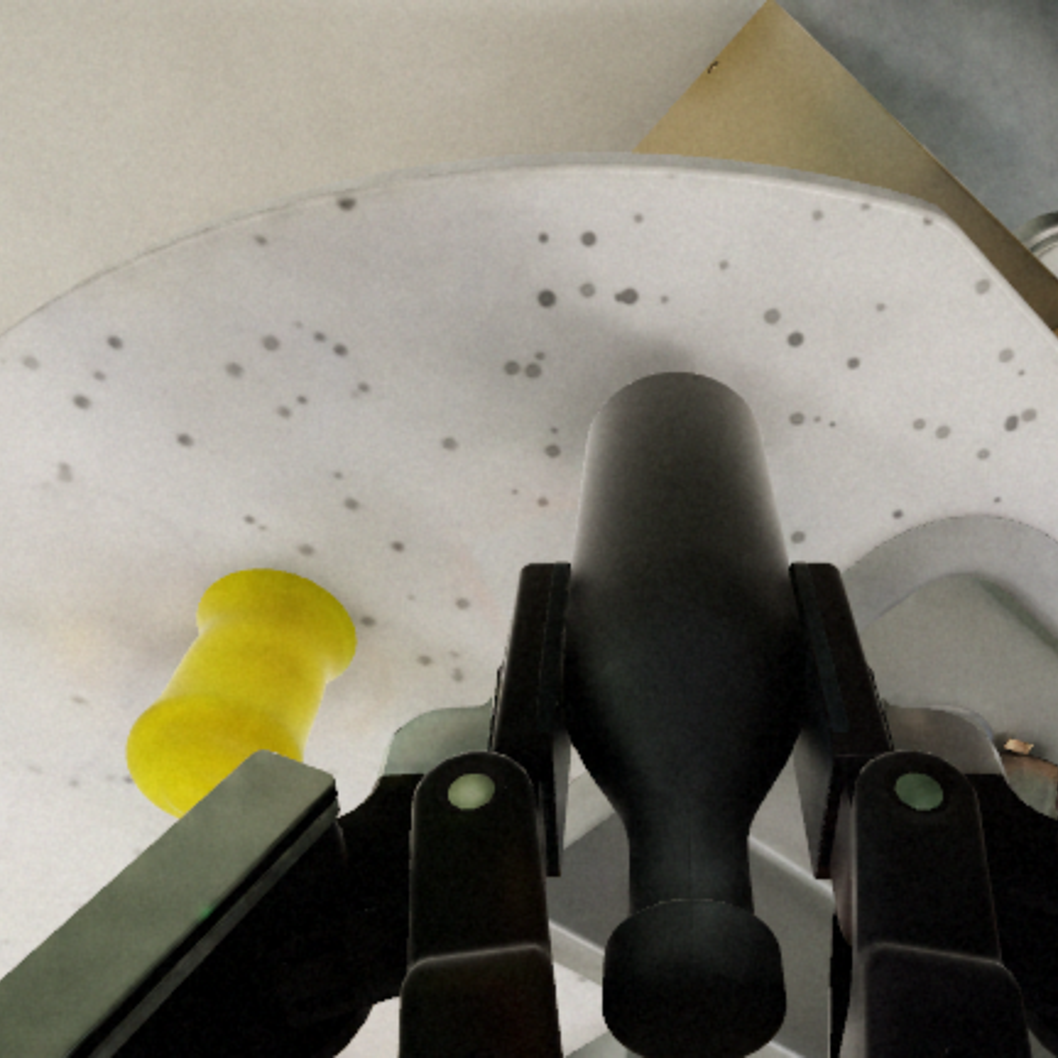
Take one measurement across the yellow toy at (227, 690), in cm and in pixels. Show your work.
Real span ≈ 2.9 cm
Edges: (179, 664), (308, 734)
Span in pixels = √((308 - 179)² + (734 - 664)²) = 147 px
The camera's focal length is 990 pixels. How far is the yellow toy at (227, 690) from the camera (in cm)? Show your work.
Distance from the camera = focal length × real span / span in pixels = 990 × 2.9 / 147 = 19.5 cm
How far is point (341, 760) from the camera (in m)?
0.24
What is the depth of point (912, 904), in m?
0.09
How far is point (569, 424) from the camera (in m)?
0.19
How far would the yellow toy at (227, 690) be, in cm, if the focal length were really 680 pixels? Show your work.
Distance from the camera = focal length × real span / span in pixels = 680 × 2.9 / 147 = 13.4 cm
